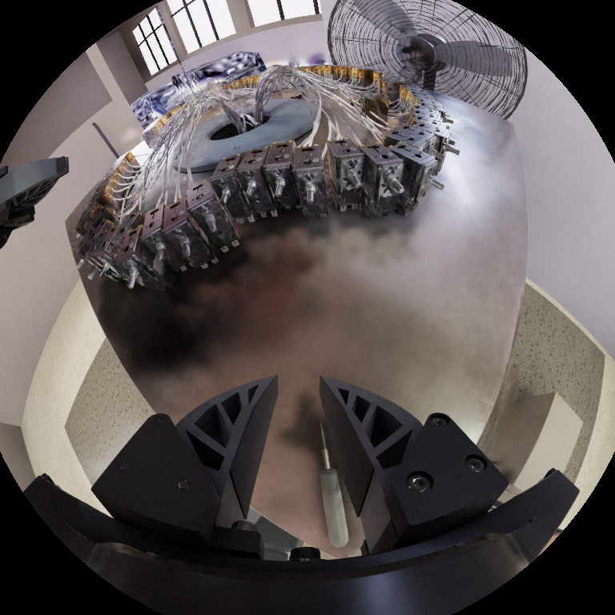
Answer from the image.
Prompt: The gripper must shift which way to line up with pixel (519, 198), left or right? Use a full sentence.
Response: The side of the gripper that pixel (519, 198) is on is the right.

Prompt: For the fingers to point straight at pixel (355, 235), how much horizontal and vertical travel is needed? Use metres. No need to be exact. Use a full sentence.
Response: In the wrist camera view, aligning the jaws with pixel (355, 235) takes a move of 0.05m to the right and 0.09m up.

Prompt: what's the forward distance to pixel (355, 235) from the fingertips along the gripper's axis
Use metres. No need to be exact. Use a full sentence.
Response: Depth-wise, along the approach, pixel (355, 235) lies in front of the fingers by 0.11m.

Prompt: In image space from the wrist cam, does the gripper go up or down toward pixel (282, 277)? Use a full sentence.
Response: To face pixel (282, 277) head-on, the arm should shift in its camera frame up.

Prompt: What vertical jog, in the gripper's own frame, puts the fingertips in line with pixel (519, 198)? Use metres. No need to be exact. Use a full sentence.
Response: On the wrist cam picture, pixel (519, 198) is away from where the fingers aim, vertically, by 0.18m up.

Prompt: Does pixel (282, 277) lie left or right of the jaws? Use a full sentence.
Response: In the photo, pixel (282, 277) is found to the left of the gripper.

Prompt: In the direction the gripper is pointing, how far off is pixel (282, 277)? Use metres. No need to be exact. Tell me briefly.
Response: The axial distance from the jaws to pixel (282, 277) is 0.10m.

